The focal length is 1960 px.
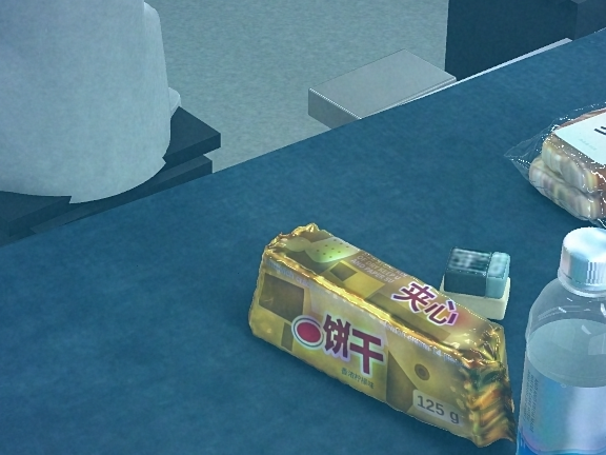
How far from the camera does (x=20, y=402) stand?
1.104 metres

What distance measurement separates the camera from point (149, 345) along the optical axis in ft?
3.769

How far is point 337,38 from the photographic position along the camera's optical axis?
3038 millimetres

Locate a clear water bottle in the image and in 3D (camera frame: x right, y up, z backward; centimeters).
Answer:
(577, 368), at (13.3, -6.8, -95.4)

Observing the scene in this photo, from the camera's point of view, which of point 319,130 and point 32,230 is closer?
point 32,230

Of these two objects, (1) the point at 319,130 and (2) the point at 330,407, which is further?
(1) the point at 319,130

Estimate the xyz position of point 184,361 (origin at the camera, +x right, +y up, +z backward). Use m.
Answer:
(-0.069, -0.078, -1.137)

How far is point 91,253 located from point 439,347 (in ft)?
0.878

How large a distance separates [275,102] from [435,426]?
1.820 meters

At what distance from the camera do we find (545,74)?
1421 mm

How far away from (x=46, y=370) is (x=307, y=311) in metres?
0.154

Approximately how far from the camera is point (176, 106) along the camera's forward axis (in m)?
1.353

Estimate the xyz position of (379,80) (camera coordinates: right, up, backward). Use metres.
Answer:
(0.058, 0.112, -1.492)

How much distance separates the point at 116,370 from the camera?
113.0 cm

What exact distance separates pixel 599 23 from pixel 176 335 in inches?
21.45

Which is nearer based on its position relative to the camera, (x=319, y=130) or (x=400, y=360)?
(x=400, y=360)

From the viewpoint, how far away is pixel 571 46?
4.775ft

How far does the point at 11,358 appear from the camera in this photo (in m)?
1.137
